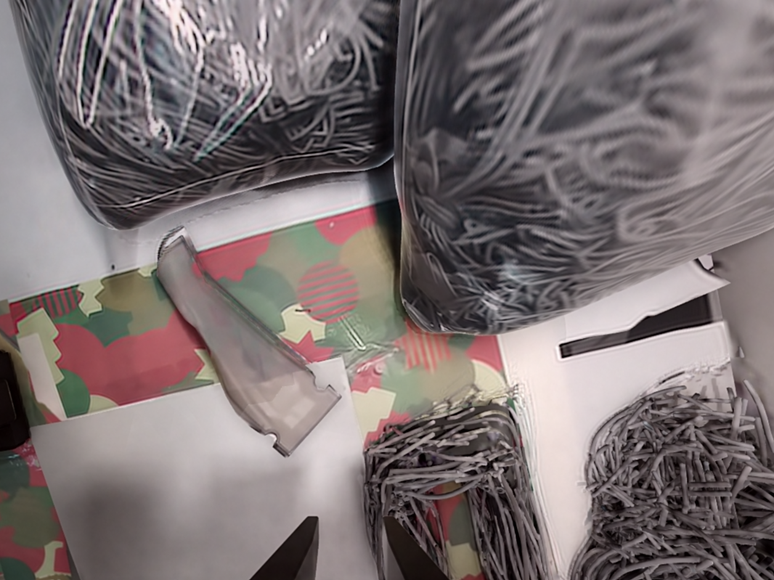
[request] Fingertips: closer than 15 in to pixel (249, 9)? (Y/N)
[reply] Y
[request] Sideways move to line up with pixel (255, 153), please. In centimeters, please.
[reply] left by 4.4 cm
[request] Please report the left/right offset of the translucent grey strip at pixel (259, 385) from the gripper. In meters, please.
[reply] left by 0.058 m
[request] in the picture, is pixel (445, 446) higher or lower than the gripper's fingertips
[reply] higher
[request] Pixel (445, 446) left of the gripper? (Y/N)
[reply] N
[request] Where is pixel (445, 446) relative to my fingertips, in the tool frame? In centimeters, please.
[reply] right by 5.4 cm, then down by 1.3 cm, then forward by 6.7 cm
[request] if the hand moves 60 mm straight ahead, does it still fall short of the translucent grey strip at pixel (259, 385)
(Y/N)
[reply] Y
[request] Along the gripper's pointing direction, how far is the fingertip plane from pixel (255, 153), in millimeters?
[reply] 44 mm
